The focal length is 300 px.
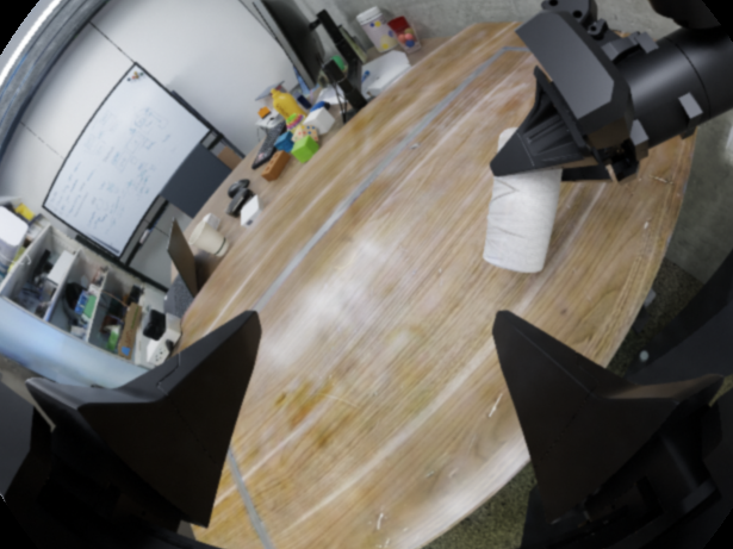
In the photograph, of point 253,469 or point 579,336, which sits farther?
point 253,469

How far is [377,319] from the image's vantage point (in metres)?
0.377

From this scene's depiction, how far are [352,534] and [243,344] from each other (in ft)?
1.049

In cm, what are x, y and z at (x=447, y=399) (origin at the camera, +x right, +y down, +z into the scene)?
(8.4, 13.0, 28.2)

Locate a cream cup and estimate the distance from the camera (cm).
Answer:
(199, 238), 77.3 cm

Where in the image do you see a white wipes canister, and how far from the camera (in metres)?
(373,23), 0.938 metres

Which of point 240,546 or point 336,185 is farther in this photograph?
point 336,185

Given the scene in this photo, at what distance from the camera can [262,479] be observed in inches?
13.53

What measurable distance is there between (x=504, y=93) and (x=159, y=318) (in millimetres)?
948

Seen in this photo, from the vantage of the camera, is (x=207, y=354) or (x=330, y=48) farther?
(x=330, y=48)

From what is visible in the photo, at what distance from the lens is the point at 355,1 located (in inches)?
37.61

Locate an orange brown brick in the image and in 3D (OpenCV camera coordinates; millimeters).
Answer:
(280, 162), at (-280, -364, 892)

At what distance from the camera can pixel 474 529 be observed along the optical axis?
75.3 centimetres

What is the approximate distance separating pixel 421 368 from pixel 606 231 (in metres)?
0.269

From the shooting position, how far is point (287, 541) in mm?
274

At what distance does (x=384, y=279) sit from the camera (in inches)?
15.84

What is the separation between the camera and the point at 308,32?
0.844m

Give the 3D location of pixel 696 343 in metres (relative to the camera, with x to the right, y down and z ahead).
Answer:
(0.607, 0.127, 0.288)

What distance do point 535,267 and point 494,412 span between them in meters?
0.156

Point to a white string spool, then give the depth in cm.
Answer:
[526, 244], 17.8 cm

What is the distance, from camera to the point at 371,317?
0.384 m
